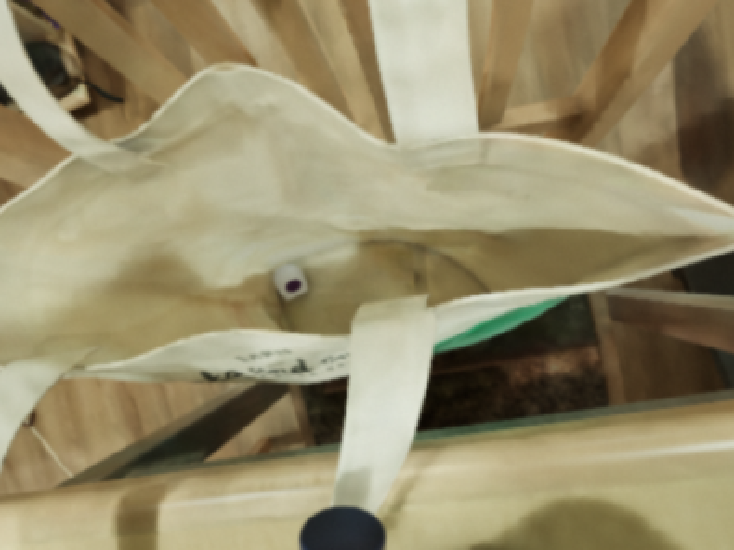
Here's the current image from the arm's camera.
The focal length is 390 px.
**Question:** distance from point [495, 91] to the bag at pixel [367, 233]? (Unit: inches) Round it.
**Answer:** Approximately 8 inches.

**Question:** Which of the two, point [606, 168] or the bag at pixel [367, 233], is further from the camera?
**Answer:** The bag at pixel [367, 233] is farther.

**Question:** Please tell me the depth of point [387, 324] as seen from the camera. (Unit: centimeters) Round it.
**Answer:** It's 13 centimeters away.

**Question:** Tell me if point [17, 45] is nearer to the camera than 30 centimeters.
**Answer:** Yes.

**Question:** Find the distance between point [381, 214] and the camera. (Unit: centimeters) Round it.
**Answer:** Its depth is about 39 centimeters.

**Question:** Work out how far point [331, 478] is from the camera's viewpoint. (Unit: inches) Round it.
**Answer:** Maybe 8 inches.

